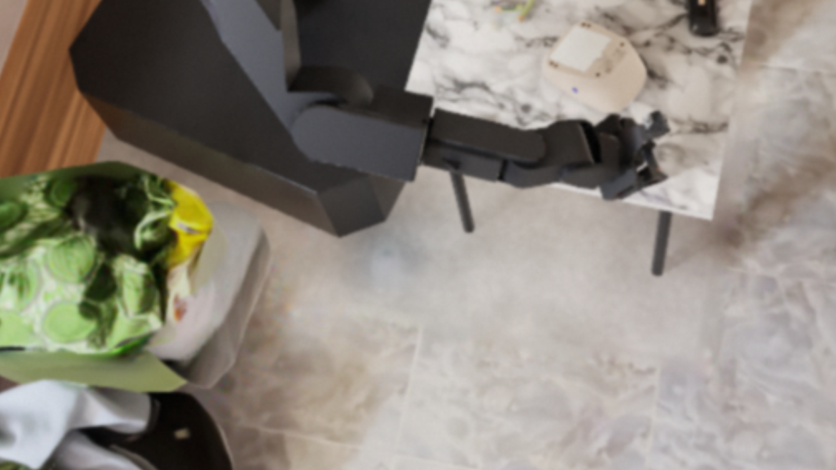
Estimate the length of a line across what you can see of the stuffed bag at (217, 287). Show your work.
Physical size ≈ 28.9 cm
Edge pixels: (182, 378), (247, 211)
Apparent size = √((247 − 182)² + (378 − 211)²) = 179 px
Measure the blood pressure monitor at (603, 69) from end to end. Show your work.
Physical size ≈ 14.0 cm
Edge pixels: (557, 40), (638, 92)
Apparent size = √((638 − 557)² + (92 − 40)²) = 96 px
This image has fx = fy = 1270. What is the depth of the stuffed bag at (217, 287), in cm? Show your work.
Distance from the camera = focal length × physical size / apparent size = 1270 × 28.9 / 179 = 205.0 cm
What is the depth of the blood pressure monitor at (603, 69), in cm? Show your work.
Distance from the camera = focal length × physical size / apparent size = 1270 × 14.0 / 96 = 185.2 cm
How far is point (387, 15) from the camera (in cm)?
219.3
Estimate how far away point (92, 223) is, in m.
1.93
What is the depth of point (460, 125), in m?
1.62
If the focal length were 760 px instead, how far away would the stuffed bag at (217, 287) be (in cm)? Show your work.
Distance from the camera = focal length × physical size / apparent size = 760 × 28.9 / 179 = 122.7 cm
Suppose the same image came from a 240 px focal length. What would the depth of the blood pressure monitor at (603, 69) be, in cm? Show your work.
Distance from the camera = focal length × physical size / apparent size = 240 × 14.0 / 96 = 35.0 cm
